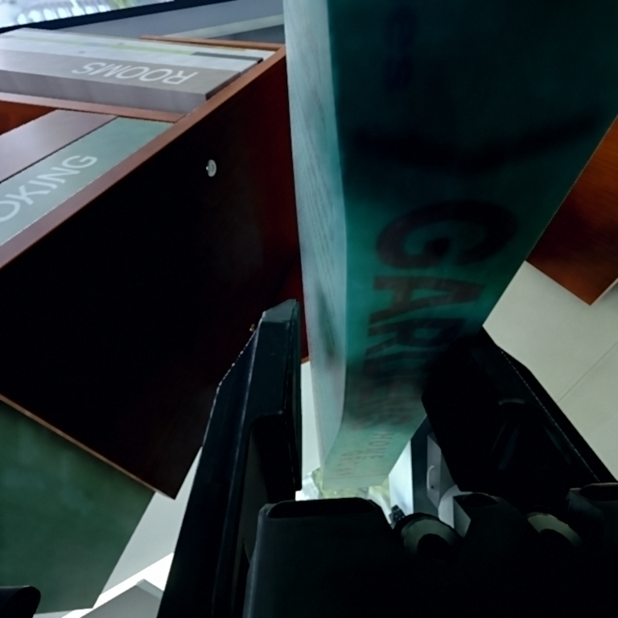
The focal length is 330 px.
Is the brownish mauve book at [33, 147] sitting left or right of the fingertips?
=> I'd say left.
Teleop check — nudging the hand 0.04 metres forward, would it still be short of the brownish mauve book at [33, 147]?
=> yes
